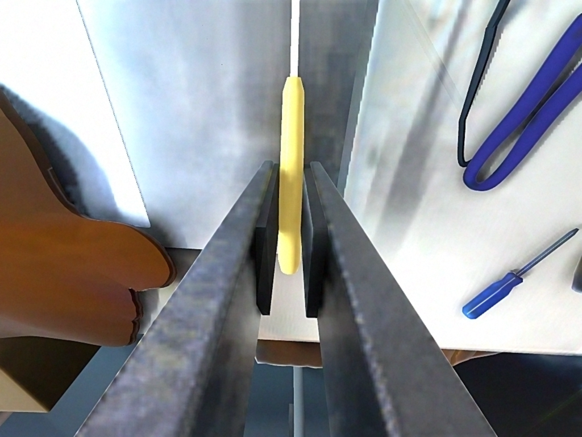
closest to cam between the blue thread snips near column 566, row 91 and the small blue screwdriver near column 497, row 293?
blue thread snips

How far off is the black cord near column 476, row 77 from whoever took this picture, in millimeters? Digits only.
103

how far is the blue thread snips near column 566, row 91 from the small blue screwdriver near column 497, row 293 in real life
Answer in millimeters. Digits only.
138

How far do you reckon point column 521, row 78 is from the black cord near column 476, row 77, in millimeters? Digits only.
24

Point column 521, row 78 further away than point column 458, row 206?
Nope

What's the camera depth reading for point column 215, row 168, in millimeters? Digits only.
123

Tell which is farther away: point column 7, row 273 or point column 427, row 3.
point column 7, row 273

